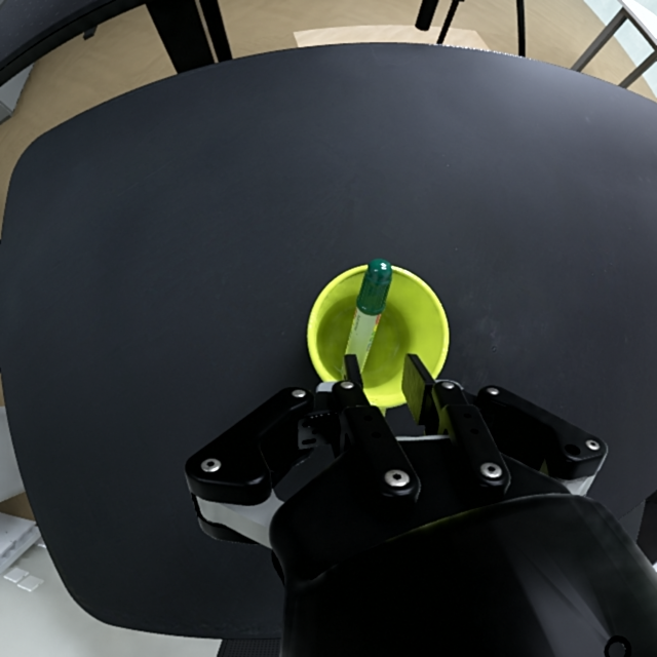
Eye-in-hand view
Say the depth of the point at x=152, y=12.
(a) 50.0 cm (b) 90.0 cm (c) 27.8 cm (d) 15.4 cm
(c) 27.8 cm

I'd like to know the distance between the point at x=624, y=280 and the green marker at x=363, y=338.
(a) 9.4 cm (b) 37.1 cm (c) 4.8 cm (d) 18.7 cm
(b) 37.1 cm

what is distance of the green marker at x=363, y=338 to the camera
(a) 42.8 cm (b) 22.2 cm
(b) 22.2 cm

